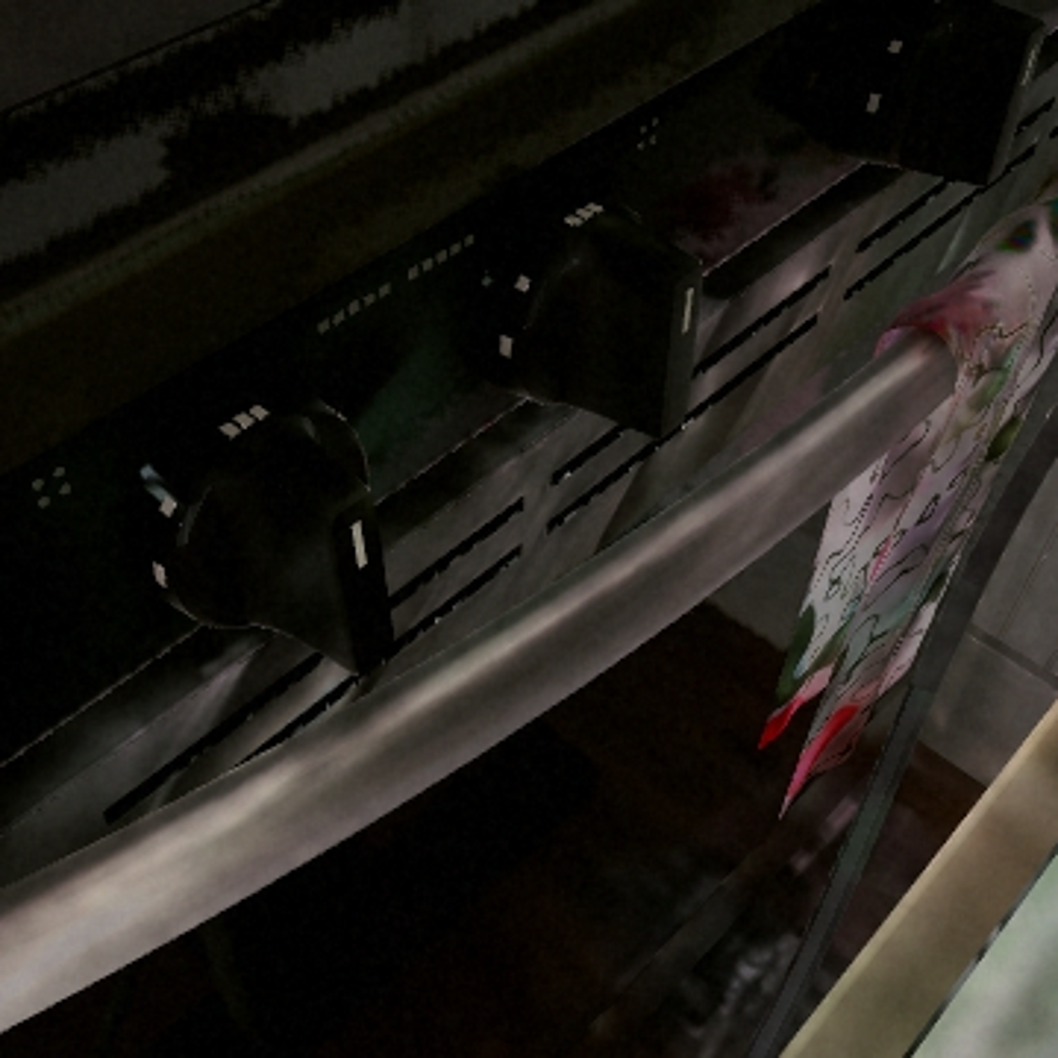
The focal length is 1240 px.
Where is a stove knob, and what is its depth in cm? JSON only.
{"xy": [947, 63], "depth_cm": 35.0}
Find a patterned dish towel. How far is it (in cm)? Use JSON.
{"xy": [856, 571], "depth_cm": 51.7}
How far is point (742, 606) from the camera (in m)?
0.56
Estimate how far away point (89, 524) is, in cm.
23.1
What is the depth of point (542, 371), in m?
0.29
